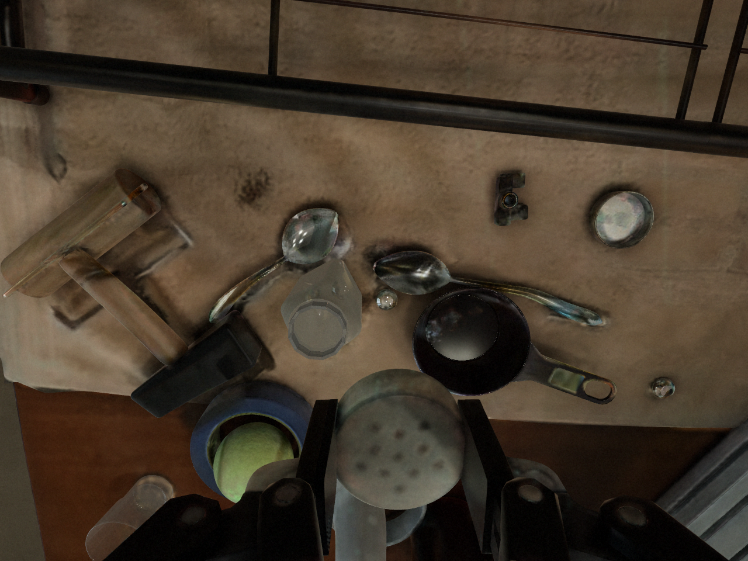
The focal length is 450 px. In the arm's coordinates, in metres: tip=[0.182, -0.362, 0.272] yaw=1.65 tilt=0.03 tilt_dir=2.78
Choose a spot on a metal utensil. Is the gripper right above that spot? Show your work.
Metal utensil: pixel (303, 241)
Spot straight below the gripper: (379, 270)
Error right in the picture ≈ -0.061 m
Error up in the picture ≈ 0.023 m
Picture right, in the arm's axes = (cos(yaw), sin(yaw)) = (cos(1.65), sin(1.65)) = (-0.079, 0.997)
Picture up, in the arm's axes = (-sin(yaw), cos(yaw)) = (-0.997, -0.079)
Move = error right · picture right + error up · picture up = -0.061 · (-0.079, 0.997) + 0.023 · (-0.997, -0.079) = (-0.018, -0.063) m
Goal = tip + move = (0.182, -0.362) + (-0.018, -0.063) = (0.164, -0.425) m
Length of the move = √((-0.018)² + (-0.063)²) = 0.066 m
Lined up (within 0.02 m)? 0.066 ≥ 0.02, so no
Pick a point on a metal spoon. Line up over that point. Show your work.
Metal spoon: pixel (411, 280)
Spot straight below the gripper: (379, 270)
Error right in the picture ≈ 0.025 m
Error up in the picture ≈ -0.009 m
Picture right, in the arm's axes = (cos(yaw), sin(yaw)) = (cos(1.65), sin(1.65)) = (-0.079, 0.997)
Picture up, in the arm's axes = (-sin(yaw), cos(yaw)) = (-0.997, -0.079)
Move = error right · picture right + error up · picture up = 0.025 · (-0.079, 0.997) + (-0.009) · (-0.997, -0.079) = (0.007, 0.026) m
Goal = tip + move = (0.182, -0.362) + (0.007, 0.026) = (0.189, -0.336) m
Length of the move = √(0.007² + 0.026²) = 0.027 m
Already lined up (within 0.02 m)? 0.027 ≥ 0.02, so no
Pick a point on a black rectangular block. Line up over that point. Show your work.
Black rectangular block: pixel (204, 363)
Spot straight below the gripper: (379, 270)
Error right in the picture ≈ -0.136 m
Error up in the picture ≈ -0.066 m
Picture right, in the arm's axes = (cos(yaw), sin(yaw)) = (cos(1.65), sin(1.65)) = (-0.079, 0.997)
Picture up, in the arm's axes = (-sin(yaw), cos(yaw)) = (-0.997, -0.079)
Move = error right · picture right + error up · picture up = -0.136 · (-0.079, 0.997) + (-0.066) · (-0.997, -0.079) = (0.077, -0.130) m
Goal = tip + move = (0.182, -0.362) + (0.077, -0.130) = (0.259, -0.492) m
Length of the move = √(0.077² + (-0.130)²) = 0.151 m
Already lined up (within 0.02 m)? 0.151 ≥ 0.02, so no
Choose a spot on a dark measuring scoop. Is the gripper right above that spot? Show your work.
Dark measuring scoop: pixel (450, 331)
Spot straight below the gripper: (379, 270)
Error right in the picture ≈ 0.059 m
Error up in the picture ≈ -0.053 m
Picture right, in the arm's axes = (cos(yaw), sin(yaw)) = (cos(1.65), sin(1.65)) = (-0.079, 0.997)
Picture up, in the arm's axes = (-sin(yaw), cos(yaw)) = (-0.997, -0.079)
Move = error right · picture right + error up · picture up = 0.059 · (-0.079, 0.997) + (-0.053) · (-0.997, -0.079) = (0.048, 0.063) m
Goal = tip + move = (0.182, -0.362) + (0.048, 0.063) = (0.230, -0.299) m
Length of the move = √(0.048² + 0.063²) = 0.079 m
Lined up (within 0.02 m)? 0.079 ≥ 0.02, so no
